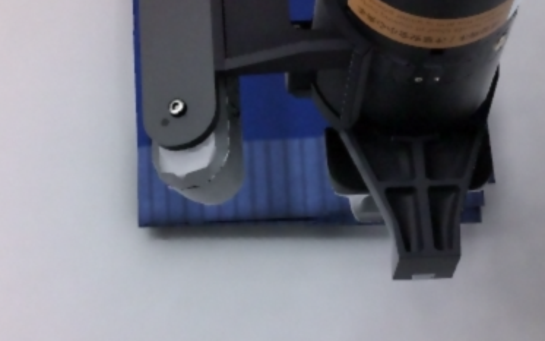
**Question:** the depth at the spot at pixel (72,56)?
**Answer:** Looking through the camera, the spot at pixel (72,56) is about 65.4 centimetres away.

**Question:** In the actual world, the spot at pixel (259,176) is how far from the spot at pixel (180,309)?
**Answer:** A straight line from the spot at pixel (259,176) to the spot at pixel (180,309) would be 6.5 centimetres long.

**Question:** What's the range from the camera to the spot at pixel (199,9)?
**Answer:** In camera coordinates, the spot at pixel (199,9) has a depth of 46.5 centimetres.

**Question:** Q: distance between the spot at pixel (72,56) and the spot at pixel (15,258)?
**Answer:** The estimated distance from the spot at pixel (15,258) to the spot at pixel (72,56) is 9.0 centimetres.

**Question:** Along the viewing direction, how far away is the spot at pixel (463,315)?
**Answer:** Looking through the camera, the spot at pixel (463,315) is about 64.3 centimetres away.

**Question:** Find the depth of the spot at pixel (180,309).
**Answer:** The camera sees the spot at pixel (180,309) at a depth of 63.6 centimetres.

